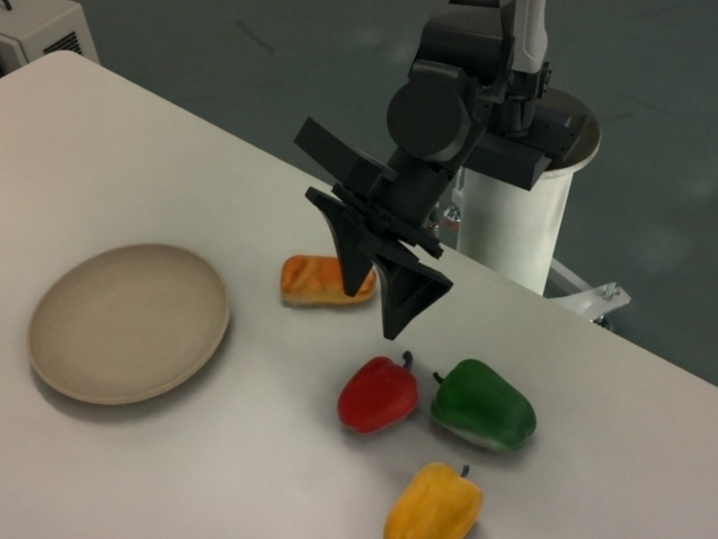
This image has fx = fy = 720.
The camera is separated from the beige round plate @ [166, 307] by 84 centimetres.
The distance separating the beige round plate @ [166, 307] and pixel [673, 422] is roughly 56 centimetres.
The red pepper @ [393, 395] and pixel [675, 325] differ in depth, and the closer of them is the red pepper @ [393, 395].
The vector from the red pepper @ [393, 395] to the green pepper @ [487, 399] has a length of 9 centimetres.
The camera depth at the green pepper @ [487, 399] is 68 centimetres.
Measured from the camera, pixel [501, 271] is 130 centimetres away.
The nearer to the camera, of the yellow pepper @ [419, 522] and pixel [581, 438], is the yellow pepper @ [419, 522].
Pixel [500, 457] has a depth from the camera of 71 centimetres.
